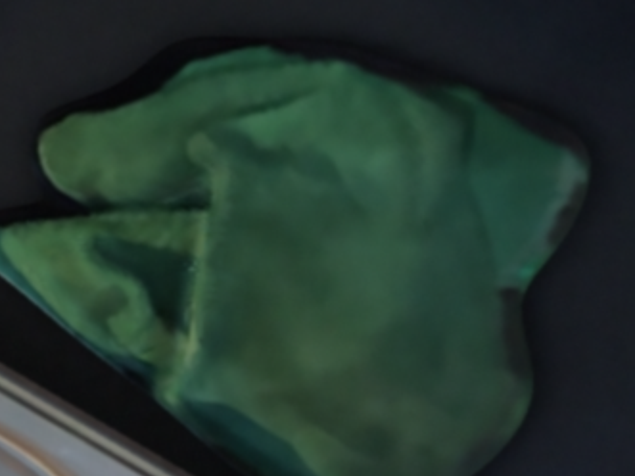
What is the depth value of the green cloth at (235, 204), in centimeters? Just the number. 29.6
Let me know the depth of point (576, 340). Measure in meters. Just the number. 0.336
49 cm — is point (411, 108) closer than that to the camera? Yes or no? Yes
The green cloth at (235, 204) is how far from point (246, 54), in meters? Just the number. 0.046
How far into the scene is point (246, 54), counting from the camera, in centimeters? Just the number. 27.8
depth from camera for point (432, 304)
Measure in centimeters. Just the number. 31.8
